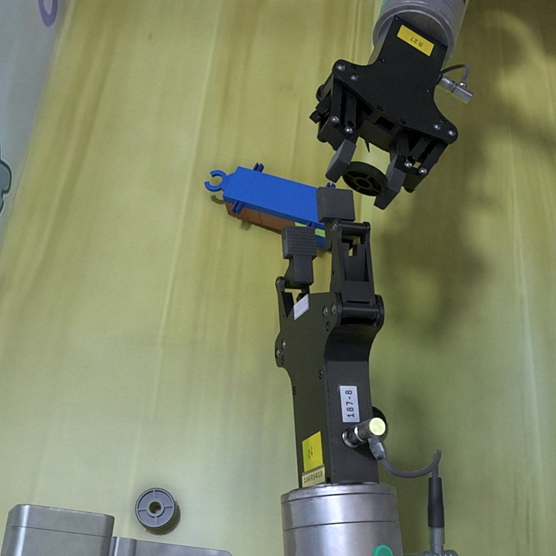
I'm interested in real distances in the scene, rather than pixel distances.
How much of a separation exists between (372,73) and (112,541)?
32.5cm

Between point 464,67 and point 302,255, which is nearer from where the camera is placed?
point 302,255

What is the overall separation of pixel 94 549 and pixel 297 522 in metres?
0.097

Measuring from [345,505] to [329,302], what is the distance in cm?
9.5

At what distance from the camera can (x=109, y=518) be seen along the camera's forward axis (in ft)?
1.254

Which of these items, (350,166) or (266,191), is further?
(266,191)

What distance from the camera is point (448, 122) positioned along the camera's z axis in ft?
1.858

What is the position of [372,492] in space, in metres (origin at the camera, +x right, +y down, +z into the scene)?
(0.044, 0.100, 0.420)

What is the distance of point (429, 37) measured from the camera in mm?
607

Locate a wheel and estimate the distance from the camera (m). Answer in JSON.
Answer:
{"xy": [157, 495], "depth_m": 0.613}

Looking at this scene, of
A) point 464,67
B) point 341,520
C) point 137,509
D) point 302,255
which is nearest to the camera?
point 341,520

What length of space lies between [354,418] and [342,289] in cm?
6.3

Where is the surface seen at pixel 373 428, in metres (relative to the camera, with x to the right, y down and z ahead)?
(0.043, 0.068, 0.406)

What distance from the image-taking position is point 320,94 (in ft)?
1.857

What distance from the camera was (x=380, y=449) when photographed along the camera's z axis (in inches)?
16.09

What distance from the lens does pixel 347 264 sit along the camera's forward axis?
0.443 metres

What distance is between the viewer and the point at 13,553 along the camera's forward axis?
0.365m

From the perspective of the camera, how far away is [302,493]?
423 millimetres
